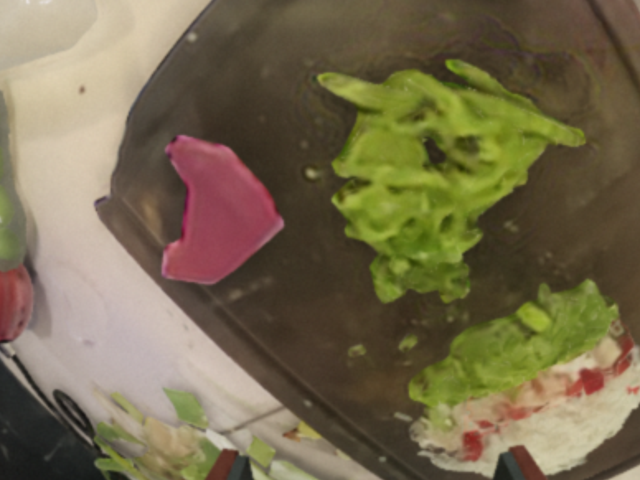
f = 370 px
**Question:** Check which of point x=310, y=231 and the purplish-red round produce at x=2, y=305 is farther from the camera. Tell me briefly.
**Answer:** The farther one is the purplish-red round produce at x=2, y=305.

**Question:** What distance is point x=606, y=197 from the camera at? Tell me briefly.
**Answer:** Close to 94 mm.

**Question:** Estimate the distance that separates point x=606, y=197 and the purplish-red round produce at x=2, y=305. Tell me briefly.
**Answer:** They're about 300 mm apart.

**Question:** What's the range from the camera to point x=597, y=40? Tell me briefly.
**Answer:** It's about 76 mm away.

